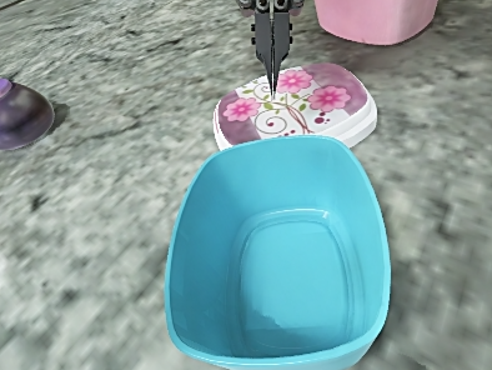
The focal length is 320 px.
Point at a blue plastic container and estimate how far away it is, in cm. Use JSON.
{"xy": [309, 305], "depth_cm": 20.7}
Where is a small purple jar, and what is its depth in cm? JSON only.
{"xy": [0, 131], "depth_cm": 39.1}
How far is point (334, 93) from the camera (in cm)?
33.0
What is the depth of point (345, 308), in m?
0.203
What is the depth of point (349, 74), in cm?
34.9
